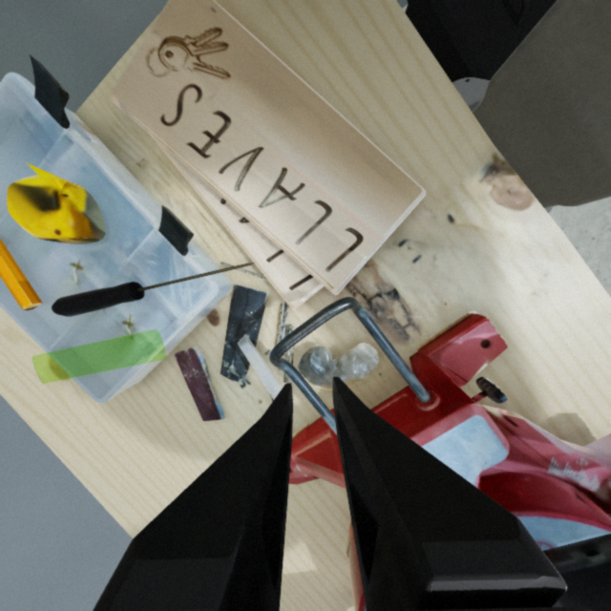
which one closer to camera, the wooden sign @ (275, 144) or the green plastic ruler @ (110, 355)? the wooden sign
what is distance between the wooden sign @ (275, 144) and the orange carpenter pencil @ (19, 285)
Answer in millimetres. approx. 297mm
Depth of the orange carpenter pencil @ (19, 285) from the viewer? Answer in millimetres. approx. 207mm
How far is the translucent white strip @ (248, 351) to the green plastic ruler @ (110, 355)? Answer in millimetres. approx. 145mm
